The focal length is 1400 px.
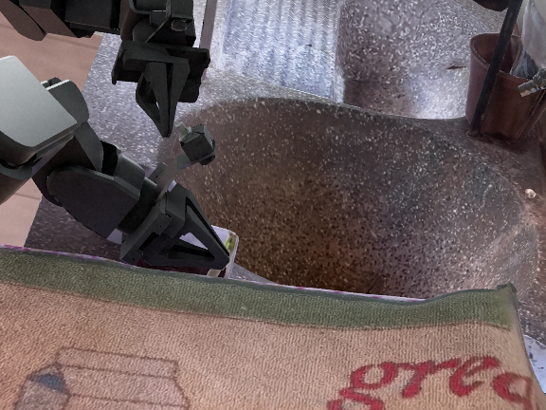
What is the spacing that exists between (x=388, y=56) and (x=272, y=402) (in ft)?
4.474

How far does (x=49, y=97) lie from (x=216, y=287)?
231mm

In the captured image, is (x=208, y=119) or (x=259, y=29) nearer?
(x=208, y=119)

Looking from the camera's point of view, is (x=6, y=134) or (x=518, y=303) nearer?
(x=6, y=134)

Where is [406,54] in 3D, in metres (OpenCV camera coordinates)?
(0.228, -0.257, 2.391)

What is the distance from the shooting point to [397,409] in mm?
1096

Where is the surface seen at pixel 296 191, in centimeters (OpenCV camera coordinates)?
(3.2, -1.9, 194.5)

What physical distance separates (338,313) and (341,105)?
0.760 m

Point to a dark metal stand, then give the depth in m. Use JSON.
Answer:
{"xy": [494, 6], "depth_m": 1.903}

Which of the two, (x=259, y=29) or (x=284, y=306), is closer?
(x=284, y=306)

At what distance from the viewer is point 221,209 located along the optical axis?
73.94 inches

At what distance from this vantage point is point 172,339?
3.846 feet

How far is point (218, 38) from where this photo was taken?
2026mm

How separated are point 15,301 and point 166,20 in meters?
0.451

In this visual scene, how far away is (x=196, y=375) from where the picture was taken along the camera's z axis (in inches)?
44.68

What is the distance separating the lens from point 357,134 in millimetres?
1947

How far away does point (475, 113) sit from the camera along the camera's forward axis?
75.93 inches

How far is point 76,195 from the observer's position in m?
1.294
